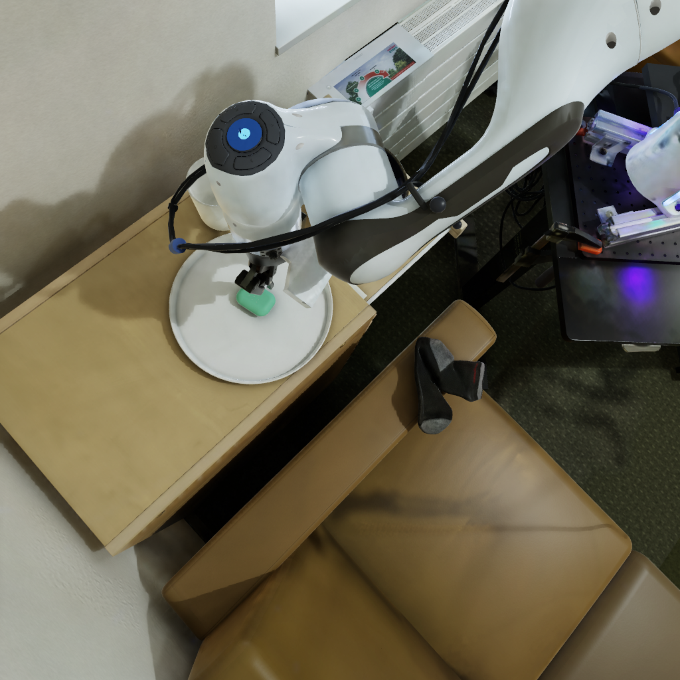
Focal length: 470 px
depth of the surface at [627, 379] (centimetres): 162
the surface at [647, 250] vs the surface at [542, 392] nearer: surface at [647, 250]
the surface at [679, 592] depth estimate (centimetres): 103
the surface at [501, 84] depth estimate (centimetres): 38
camera range to the surface at [152, 549] (centimetres): 90
